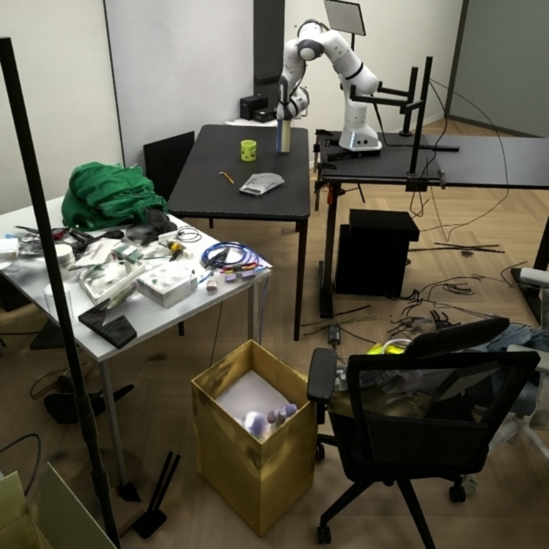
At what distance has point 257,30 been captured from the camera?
423.3 cm

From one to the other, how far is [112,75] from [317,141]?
131.6 centimetres

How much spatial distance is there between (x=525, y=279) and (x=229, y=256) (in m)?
1.216

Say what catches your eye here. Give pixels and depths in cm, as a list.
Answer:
- green cloth (96, 197): 261.4 cm
- silver metal plate (255, 185): 301.2 cm
- black box (247, 103): 430.0 cm
- black chair (352, 428): 203.1 cm

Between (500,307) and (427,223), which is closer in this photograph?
(500,307)

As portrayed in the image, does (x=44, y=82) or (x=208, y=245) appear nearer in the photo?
(x=208, y=245)

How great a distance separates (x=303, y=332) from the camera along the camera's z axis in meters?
3.255

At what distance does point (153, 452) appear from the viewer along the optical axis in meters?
2.521

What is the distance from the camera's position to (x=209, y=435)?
7.267 feet

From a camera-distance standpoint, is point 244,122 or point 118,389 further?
point 244,122

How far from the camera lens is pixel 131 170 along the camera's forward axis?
277.1cm

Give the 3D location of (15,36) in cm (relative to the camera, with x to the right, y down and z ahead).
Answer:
(-135.8, -124.5, 308.3)

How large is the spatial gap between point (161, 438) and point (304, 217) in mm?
1197

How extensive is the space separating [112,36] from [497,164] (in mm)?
2303

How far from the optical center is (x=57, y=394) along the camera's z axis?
270.8 cm

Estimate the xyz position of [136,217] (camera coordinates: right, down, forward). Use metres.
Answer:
(-0.635, -0.261, 2.701)

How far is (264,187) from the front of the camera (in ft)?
9.815

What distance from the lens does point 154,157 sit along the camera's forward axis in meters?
3.985
